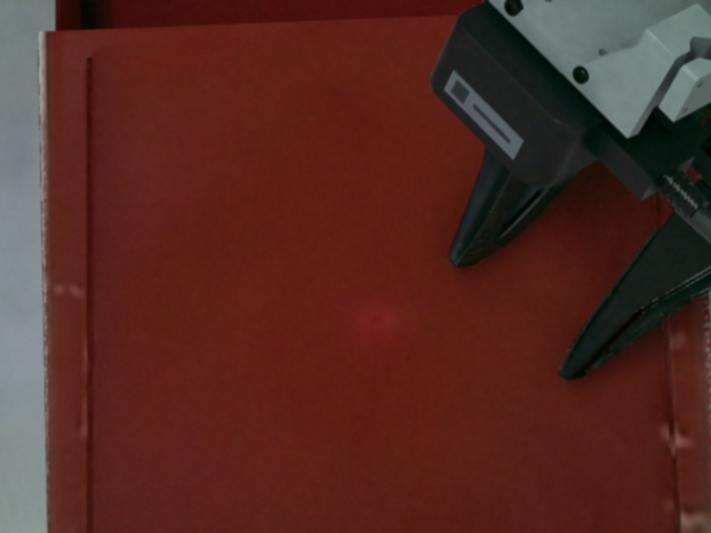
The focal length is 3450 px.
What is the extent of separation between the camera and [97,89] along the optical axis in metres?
0.962

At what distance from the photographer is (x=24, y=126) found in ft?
3.929

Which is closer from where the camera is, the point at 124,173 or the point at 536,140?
the point at 536,140

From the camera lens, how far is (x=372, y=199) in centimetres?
94.7

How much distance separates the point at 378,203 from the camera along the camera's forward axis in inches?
37.26

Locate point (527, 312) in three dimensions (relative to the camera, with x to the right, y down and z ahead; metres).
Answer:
(0.046, 0.012, 0.933)

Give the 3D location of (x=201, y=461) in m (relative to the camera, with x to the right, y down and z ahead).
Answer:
(-0.041, 0.052, 0.919)

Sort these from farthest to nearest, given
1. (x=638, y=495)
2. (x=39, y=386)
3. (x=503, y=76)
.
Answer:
(x=39, y=386) → (x=638, y=495) → (x=503, y=76)

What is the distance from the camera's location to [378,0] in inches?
41.21

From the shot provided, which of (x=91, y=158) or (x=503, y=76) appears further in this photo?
(x=91, y=158)

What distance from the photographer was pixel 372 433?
92.1 cm

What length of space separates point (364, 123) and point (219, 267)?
0.058 metres

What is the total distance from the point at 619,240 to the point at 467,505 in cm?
8.7

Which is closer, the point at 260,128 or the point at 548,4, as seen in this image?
the point at 548,4

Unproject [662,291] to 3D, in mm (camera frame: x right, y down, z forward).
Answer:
(78, 6, 882)

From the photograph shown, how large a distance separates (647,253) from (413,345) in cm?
8.0

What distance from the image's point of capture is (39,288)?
3.851 feet

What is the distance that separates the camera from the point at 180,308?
36.85 inches

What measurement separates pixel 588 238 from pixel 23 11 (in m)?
0.338

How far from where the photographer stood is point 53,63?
96.5cm

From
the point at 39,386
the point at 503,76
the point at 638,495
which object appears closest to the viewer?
the point at 503,76

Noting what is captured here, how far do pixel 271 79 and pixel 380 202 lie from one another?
0.159 feet

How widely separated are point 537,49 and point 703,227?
5.8 cm
